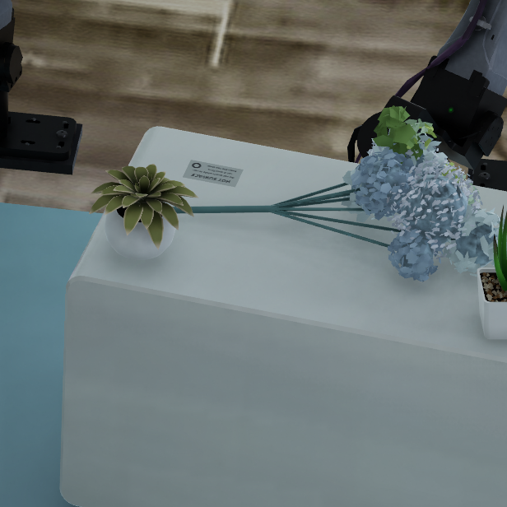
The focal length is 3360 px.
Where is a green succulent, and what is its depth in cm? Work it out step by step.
Location: (146, 210)
Edge pixels: (108, 241), (164, 176)
Apparent size = √((164 − 108)² + (241 − 176)²) = 86 px
Physical size ≈ 7.5 cm
Distance = focal length × physical size ÷ apparent size = 3360 × 7.5 ÷ 86 = 293.0 cm
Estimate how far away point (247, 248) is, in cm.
293.8
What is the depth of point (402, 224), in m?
2.988
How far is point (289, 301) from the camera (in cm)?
287.9
